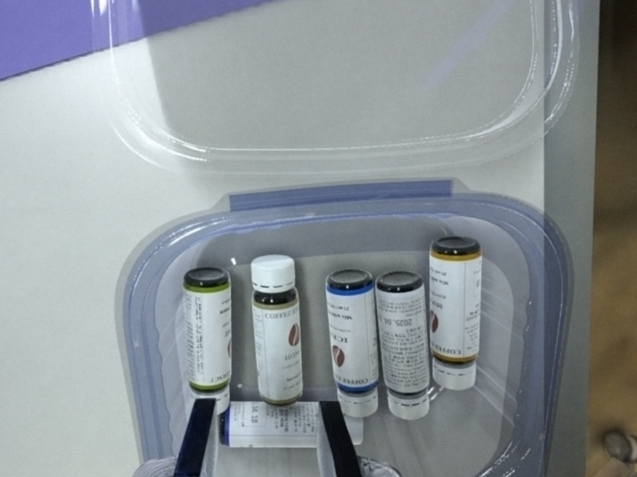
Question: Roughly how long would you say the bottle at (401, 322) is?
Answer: 7.9 centimeters

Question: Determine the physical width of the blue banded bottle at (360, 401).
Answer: 2.3 centimeters

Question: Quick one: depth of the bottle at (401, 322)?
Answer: 22.3 centimeters

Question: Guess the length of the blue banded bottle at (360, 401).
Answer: 7.9 centimeters

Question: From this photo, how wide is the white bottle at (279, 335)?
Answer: 2.3 centimeters

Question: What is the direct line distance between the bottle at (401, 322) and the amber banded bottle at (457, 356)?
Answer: 3.5 centimeters

